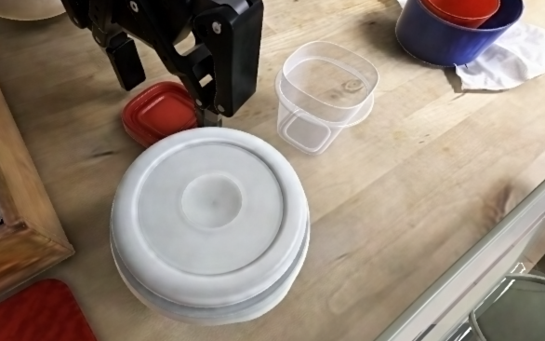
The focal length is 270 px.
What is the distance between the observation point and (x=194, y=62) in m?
0.158

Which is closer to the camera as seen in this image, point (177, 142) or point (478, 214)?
point (177, 142)

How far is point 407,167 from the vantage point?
247 mm

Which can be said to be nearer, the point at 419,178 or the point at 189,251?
the point at 189,251

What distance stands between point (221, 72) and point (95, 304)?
6.13 inches

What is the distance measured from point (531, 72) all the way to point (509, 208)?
0.610 ft

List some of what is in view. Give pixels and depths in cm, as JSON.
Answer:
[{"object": "small clear plastic container", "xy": [309, 100], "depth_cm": 18.3}, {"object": "white crumpled sheet", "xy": [516, 59], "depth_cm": 33.0}, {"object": "white lid", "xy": [198, 260], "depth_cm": 9.7}, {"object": "wooden condiment tray", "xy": [4, 252], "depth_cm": 12.1}]

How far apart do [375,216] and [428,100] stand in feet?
0.521

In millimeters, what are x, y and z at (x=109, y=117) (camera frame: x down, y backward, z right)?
(-45, -225, -144)

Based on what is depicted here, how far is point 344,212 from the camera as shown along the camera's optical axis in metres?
0.212

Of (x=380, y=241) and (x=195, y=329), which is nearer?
(x=195, y=329)

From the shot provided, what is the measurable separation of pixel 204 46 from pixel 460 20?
26.7 centimetres

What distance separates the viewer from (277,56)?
30.4 centimetres

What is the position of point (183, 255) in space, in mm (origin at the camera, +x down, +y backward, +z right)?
(33, -97, -34)

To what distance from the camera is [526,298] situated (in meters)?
0.254

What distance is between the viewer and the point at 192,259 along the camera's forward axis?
9.7 centimetres

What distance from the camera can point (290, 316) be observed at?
0.166m

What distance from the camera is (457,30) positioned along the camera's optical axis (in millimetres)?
292
